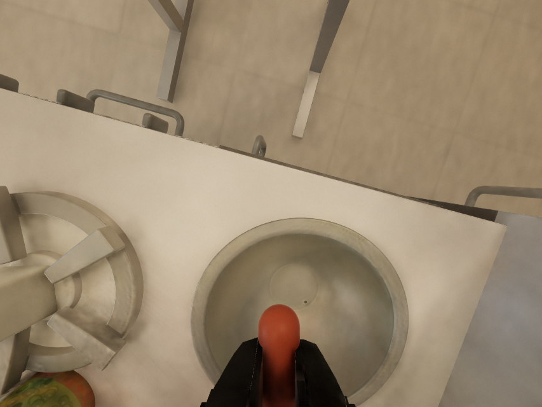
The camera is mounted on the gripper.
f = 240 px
Question: Estimate the camera's range to the spot at pixel 216,297. Measure in inches.
Answer: around 7.6 in

Question: The spot at pixel 346,248: less than 10 in from camera? Answer yes or no.
Answer: yes

Question: Is the distance from the camera to the spot at pixel 169,68 greater than the distance to the spot at pixel 2,404? Answer yes or no.
Answer: yes

Question: Who's closer to the camera, the spot at pixel 291,339 or the spot at pixel 199,210?
Answer: the spot at pixel 291,339

